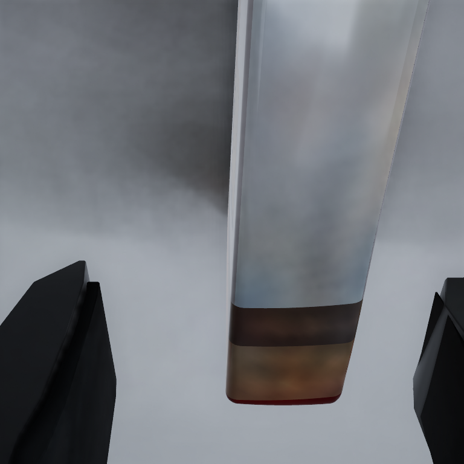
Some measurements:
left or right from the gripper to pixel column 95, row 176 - Left.
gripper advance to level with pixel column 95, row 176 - 4 centimetres.
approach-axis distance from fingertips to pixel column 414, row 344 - 3 centimetres.
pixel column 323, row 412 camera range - 16 centimetres.
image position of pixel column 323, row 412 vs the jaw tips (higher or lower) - Lower.
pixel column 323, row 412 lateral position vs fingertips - Right 2 centimetres.
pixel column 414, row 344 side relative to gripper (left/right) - Right.
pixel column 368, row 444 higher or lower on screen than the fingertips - Lower.
